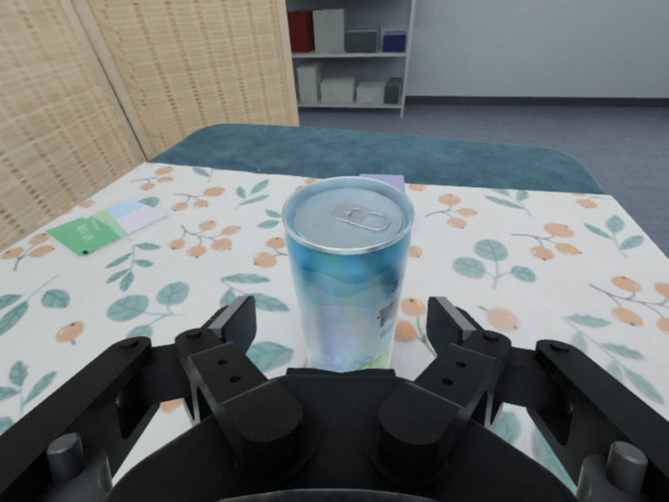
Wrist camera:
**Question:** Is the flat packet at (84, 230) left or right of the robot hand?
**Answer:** left

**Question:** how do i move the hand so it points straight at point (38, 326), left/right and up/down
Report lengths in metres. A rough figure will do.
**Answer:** 0.27 left; 0.06 down

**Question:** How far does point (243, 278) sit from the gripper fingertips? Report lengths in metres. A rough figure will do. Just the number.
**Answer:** 0.18

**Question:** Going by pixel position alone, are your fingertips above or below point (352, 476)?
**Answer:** above

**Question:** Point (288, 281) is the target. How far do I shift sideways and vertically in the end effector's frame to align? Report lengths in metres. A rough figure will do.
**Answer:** 0.05 left; 0.03 down

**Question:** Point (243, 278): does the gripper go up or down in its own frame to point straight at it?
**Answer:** down

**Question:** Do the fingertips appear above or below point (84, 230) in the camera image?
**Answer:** below

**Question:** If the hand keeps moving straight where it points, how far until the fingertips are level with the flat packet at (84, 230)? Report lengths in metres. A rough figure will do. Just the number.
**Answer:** 0.21

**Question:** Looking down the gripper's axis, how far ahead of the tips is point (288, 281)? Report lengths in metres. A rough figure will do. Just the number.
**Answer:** 0.14

